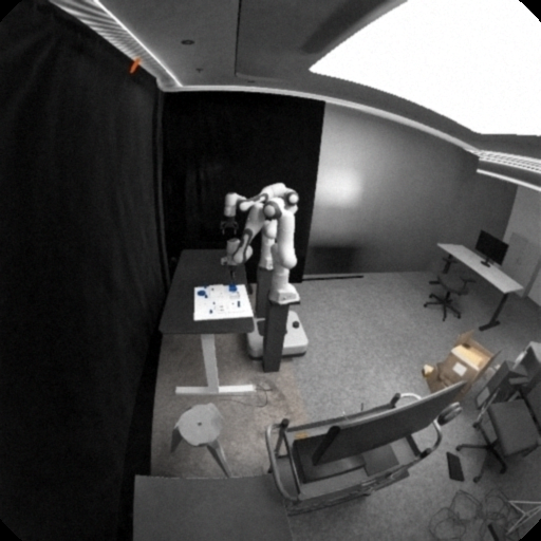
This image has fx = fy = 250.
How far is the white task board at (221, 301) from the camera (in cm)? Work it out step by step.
Physical span: about 37.5 cm
Opposite edges: (194, 303), (248, 300)
Span in pixels = sqrt((248 - 194)^2 + (303 - 300)^2) = 54 px
Distance from the camera = focal length * physical span / span in pixels = 250 * 37.5 / 54 = 173.6 cm
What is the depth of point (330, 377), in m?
2.112
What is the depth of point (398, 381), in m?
2.049
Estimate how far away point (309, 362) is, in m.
2.265
